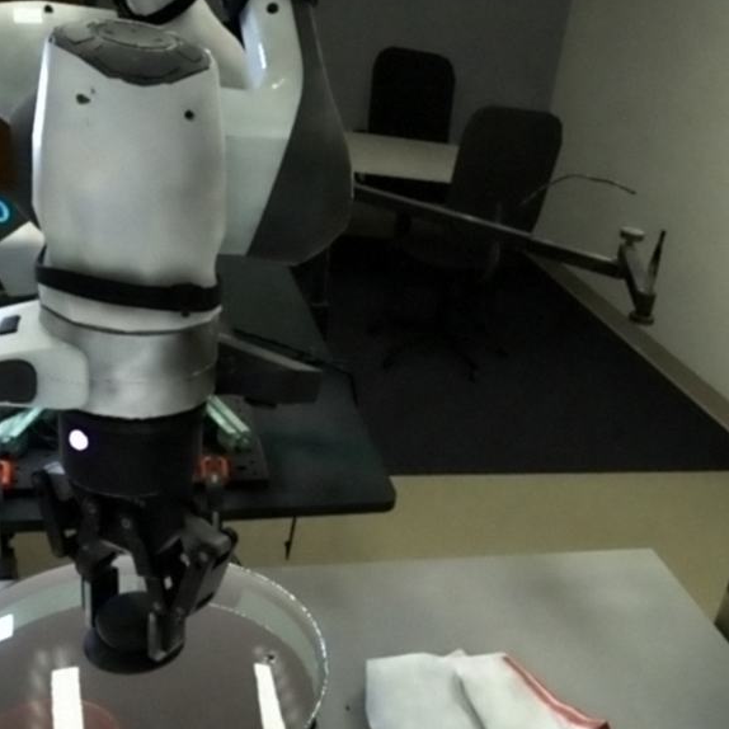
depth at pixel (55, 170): 44.4 cm
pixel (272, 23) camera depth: 56.8 cm
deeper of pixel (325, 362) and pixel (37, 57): pixel (325, 362)
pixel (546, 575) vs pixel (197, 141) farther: pixel (546, 575)
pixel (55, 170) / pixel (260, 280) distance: 119.0 cm
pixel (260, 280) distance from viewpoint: 163.3 cm
